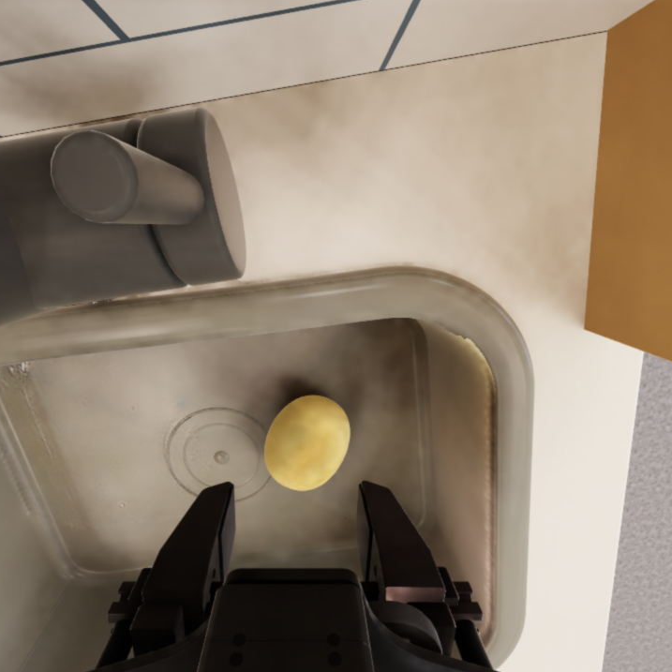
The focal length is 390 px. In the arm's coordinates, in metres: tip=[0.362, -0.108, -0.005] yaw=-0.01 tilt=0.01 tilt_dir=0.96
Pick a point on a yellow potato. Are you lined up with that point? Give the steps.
Yellow potato: pixel (307, 439)
Spot straight below the gripper: (298, 474)
Gap right in the picture ≈ 0.004 m
Gap up in the picture ≈ 0.017 m
Picture right, in the arm's axes = (cos(yaw), sin(yaw)) = (cos(-0.01), sin(-0.01)) = (1.000, -0.010)
Picture up, in the arm's axes = (-sin(yaw), cos(yaw)) = (0.010, 1.000)
Move = gap right × picture right + gap up × picture up = 0.004 × (1.000, -0.010) + 0.017 × (0.010, 1.000) = (0.004, 0.017) m
New position = tip + move = (0.362, -0.108) + (0.004, 0.017) = (0.366, -0.091) m
Length of the move = √(0.004² + 0.017²) = 0.017 m
Lined up (within 0.02 m)? 0.017 < 0.02, so yes
